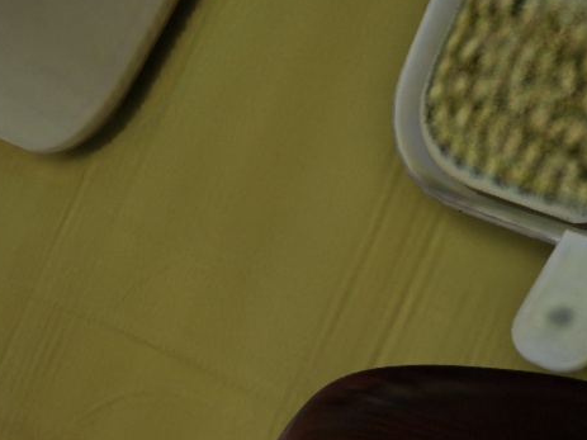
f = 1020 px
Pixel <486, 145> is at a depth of 264 mm.
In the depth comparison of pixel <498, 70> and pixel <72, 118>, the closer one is pixel <498, 70>.
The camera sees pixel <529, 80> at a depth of 263 mm.
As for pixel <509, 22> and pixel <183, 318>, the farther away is pixel <183, 318>.
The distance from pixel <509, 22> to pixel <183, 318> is 138 mm.
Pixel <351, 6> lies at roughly 334 mm from the camera.
